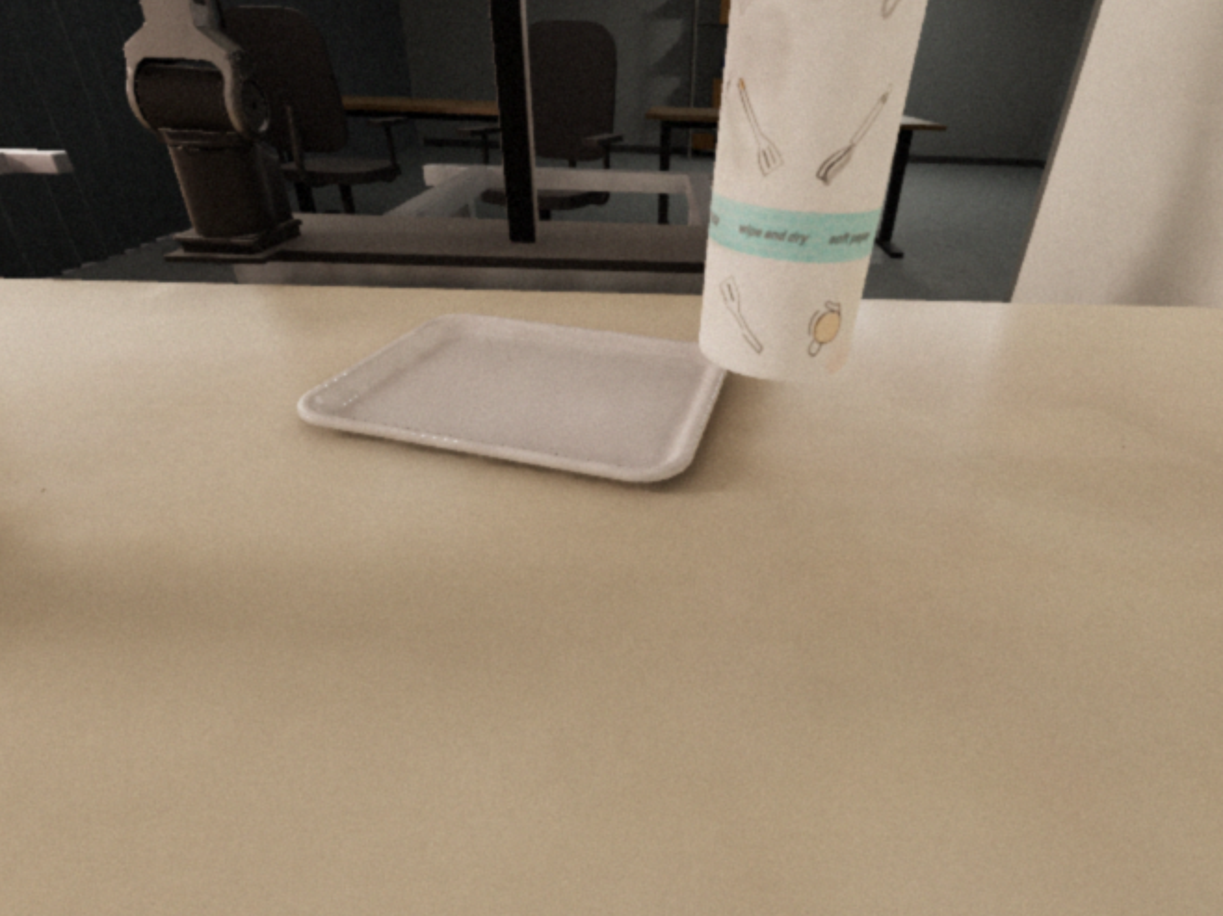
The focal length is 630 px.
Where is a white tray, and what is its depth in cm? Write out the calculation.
Position in the image: (539, 368)
Edge pixels: (345, 369), (709, 418)
Span in pixels = sqrt((709 - 345)^2 + (418 - 369)^2) = 367 px
Real span: about 26.3 cm
Distance = focal length * real span / span in pixels = 630 * 26.3 / 367 = 45.1 cm
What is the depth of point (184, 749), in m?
0.214
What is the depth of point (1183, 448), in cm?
41.3
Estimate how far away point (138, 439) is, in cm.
38.1
